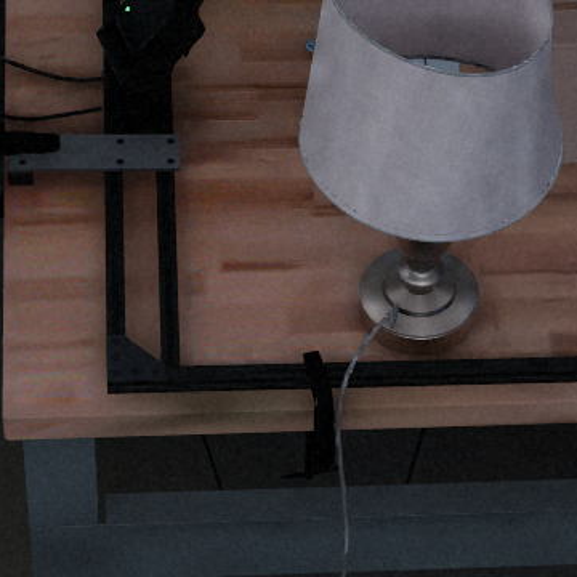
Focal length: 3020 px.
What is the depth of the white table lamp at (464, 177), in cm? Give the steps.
Physical span ≈ 24.2 cm
Endpoints: (311, 177), (557, 177)
Span in pixels = 557 - 311 = 246 px
Depth = focal length * physical span / span in pixels = 3020 * 24.2 / 246 = 297.1 cm
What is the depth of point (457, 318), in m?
3.161
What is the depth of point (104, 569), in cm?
341.1
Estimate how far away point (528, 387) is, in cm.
315.1
